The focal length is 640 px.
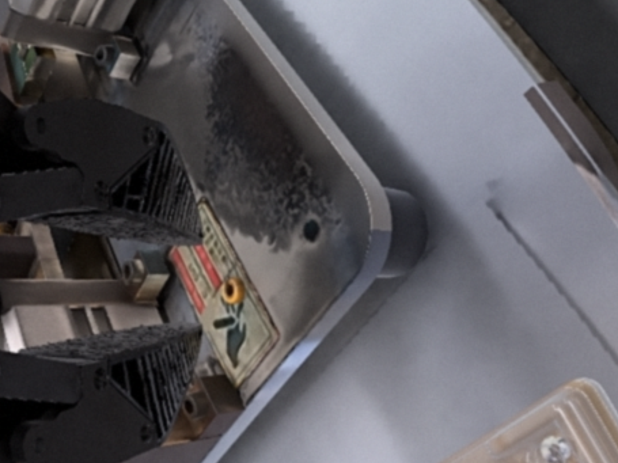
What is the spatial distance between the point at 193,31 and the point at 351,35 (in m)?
0.069

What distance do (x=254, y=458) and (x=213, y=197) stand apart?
130 mm

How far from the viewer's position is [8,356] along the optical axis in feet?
0.345

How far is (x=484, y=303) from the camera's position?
218mm

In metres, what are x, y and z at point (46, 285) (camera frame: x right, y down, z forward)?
(-0.108, 0.020, 0.249)

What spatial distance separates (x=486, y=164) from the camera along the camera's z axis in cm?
22.2

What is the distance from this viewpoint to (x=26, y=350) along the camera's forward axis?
0.463 feet

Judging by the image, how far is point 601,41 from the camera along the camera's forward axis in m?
0.615

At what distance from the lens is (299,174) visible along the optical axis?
22.1 centimetres

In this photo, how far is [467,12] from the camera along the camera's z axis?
232mm

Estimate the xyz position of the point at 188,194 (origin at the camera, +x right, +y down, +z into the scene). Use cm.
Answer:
(-3.5, -1.1, 18.2)

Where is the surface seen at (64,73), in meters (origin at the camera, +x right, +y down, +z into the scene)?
(-0.140, -0.091, 0.344)

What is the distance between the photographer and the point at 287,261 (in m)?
0.223

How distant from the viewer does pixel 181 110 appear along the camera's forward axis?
0.276 metres

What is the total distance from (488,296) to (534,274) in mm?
19

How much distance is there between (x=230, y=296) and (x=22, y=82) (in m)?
0.173
